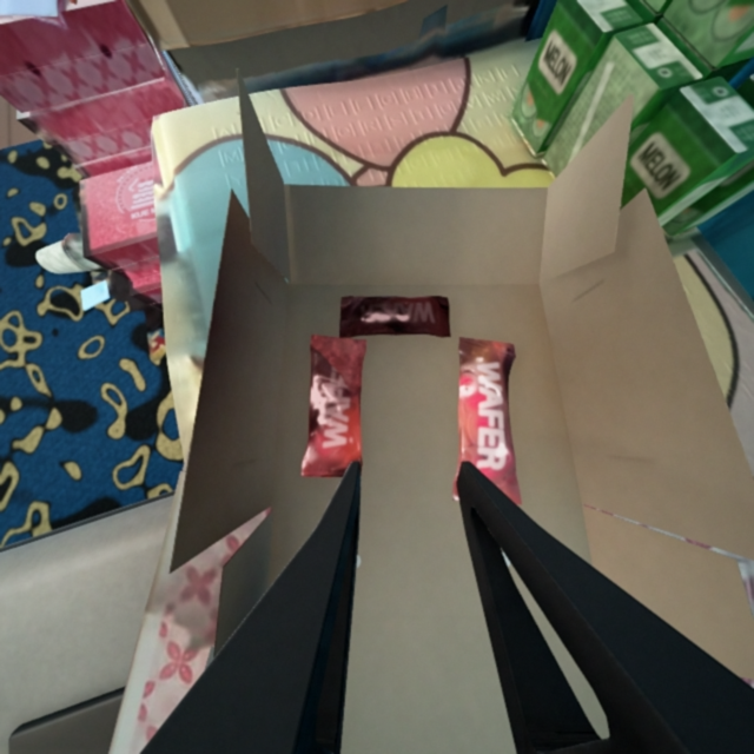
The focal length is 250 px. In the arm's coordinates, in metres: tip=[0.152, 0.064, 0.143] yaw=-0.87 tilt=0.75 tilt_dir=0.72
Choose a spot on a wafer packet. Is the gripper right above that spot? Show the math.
Wafer packet: pixel (410, 319)
Where the gripper would land: (398, 454)
Offset right in the image ≈ 0.009 m
Offset up in the image ≈ 0.088 m
Image right, in the arm's axes = (cos(yaw), sin(yaw)) = (cos(-0.87), sin(-0.87)) = (0.645, -0.764)
Image up, in the arm's axes = (-sin(yaw), cos(yaw)) = (0.764, 0.645)
Move = offset right * image right + offset up * image up = 0.009 * (0.645, -0.764) + 0.088 * (0.764, 0.645) = (0.073, 0.050) m
Target = tip + move = (0.152, 0.064) + (0.073, 0.050) = (0.225, 0.114) m
Length of the move = sqrt(0.073^2 + 0.050^2) = 0.088 m
Lined up (within 0.02 m)? 0.088 >= 0.02, so no
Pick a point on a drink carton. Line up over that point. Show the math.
Drink carton: pixel (534, 112)
Where the gripper would land: (398, 454)
Offset right in the image ≈ 0.118 m
Offset up in the image ≈ 0.276 m
Image right, in the arm's axes = (cos(yaw), sin(yaw)) = (cos(-0.87), sin(-0.87)) = (0.645, -0.764)
Image up, in the arm's axes = (-sin(yaw), cos(yaw)) = (0.764, 0.645)
Move = offset right * image right + offset up * image up = 0.118 * (0.645, -0.764) + 0.276 * (0.764, 0.645) = (0.287, 0.088) m
Target = tip + move = (0.152, 0.064) + (0.287, 0.088) = (0.439, 0.152) m
Length of the move = sqrt(0.287^2 + 0.088^2) = 0.300 m
Lined up before the move (within 0.02 m)? 0.300 >= 0.02, so no
